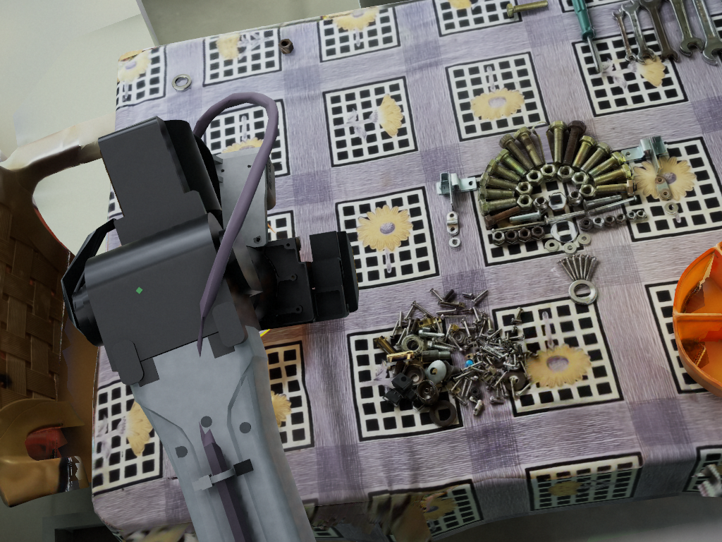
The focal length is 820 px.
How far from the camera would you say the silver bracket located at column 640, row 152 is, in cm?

102.7 centimeters

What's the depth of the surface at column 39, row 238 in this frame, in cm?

125.0 centimeters

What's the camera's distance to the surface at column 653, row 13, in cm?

112.3 centimeters

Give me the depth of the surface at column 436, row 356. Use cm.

93.6 centimeters

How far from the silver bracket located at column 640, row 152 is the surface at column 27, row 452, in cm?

85.2 centimeters

